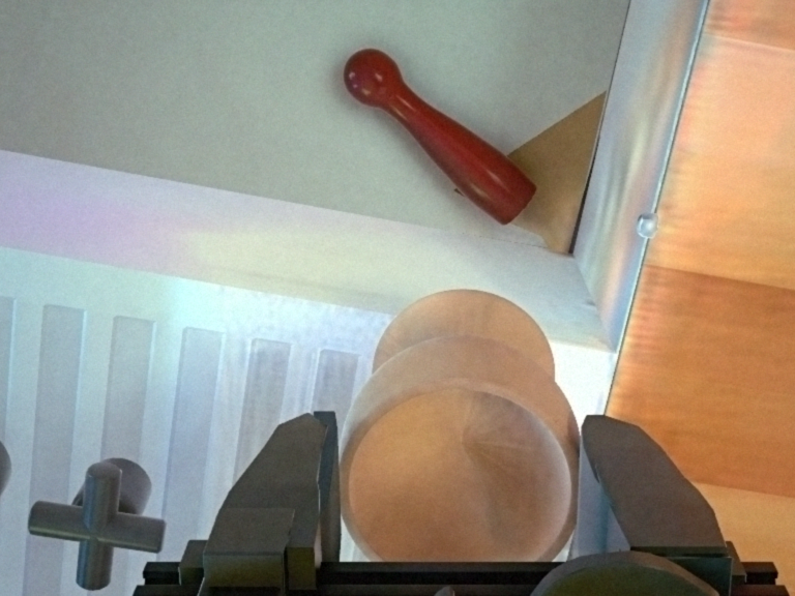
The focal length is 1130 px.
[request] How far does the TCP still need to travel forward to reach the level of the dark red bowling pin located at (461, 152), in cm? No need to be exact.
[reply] 16cm.
